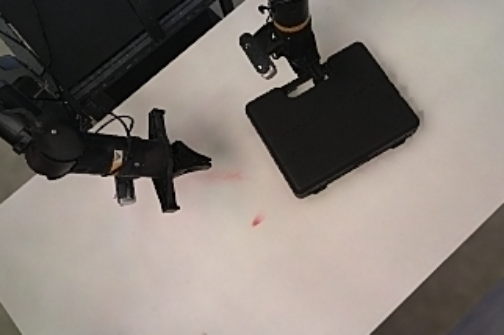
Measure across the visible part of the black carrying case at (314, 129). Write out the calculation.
Actual size ≈ 26.6 cm
Edge pixels: (270, 155), (392, 84)
Apparent size = √((392 − 270)² + (155 − 84)²) = 141 px
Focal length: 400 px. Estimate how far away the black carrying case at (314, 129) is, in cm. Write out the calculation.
Depth = focal length × actual size ÷ apparent size = 400 × 26.6 ÷ 141 = 75.5 cm
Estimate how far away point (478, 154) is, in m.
0.771
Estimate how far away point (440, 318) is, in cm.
139.8
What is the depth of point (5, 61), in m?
0.684
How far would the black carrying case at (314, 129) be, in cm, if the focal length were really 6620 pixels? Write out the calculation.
Depth = focal length × actual size ÷ apparent size = 6620 × 26.6 ÷ 141 = 1248.9 cm
